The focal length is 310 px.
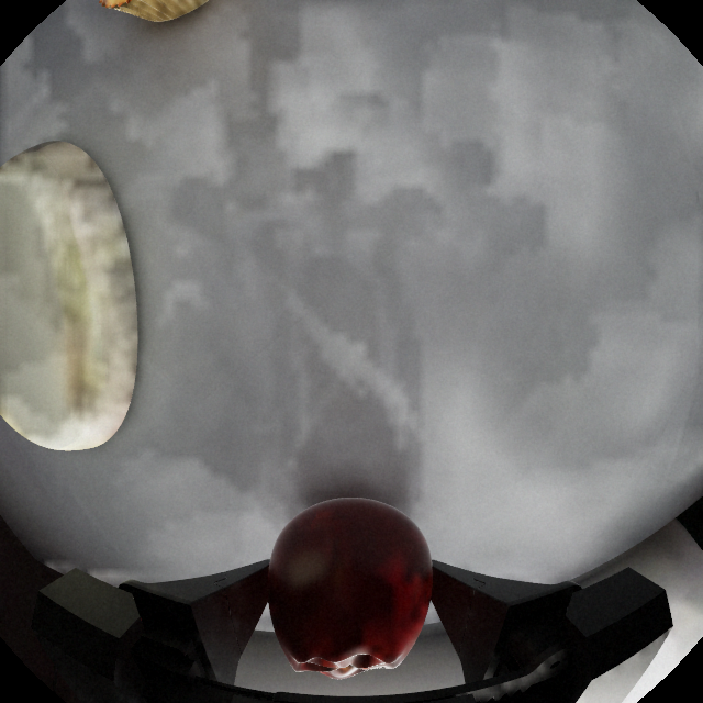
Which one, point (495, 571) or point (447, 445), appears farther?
point (495, 571)

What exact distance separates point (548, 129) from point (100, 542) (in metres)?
0.431

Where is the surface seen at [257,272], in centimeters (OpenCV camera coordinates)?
(-3.6, -3.0, 11.4)

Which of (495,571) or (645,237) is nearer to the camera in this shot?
(645,237)

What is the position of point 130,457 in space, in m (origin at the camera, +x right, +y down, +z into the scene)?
(-0.132, 0.063, 0.146)

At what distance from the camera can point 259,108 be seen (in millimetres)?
93

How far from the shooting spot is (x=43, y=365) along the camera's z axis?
0.097 meters

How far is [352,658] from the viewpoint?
7.1 centimetres

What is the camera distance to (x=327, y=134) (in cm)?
9.7

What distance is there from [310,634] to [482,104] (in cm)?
20.5

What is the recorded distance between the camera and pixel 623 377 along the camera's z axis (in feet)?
0.420

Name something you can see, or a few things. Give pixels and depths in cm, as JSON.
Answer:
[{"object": "red apple", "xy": [367, 559], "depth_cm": 9.2}]

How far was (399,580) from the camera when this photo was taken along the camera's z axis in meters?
0.090

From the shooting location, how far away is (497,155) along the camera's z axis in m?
0.098

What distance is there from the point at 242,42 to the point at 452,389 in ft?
0.593

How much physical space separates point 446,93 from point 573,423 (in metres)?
0.170

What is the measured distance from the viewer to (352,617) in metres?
0.074

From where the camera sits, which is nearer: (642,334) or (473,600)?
(473,600)
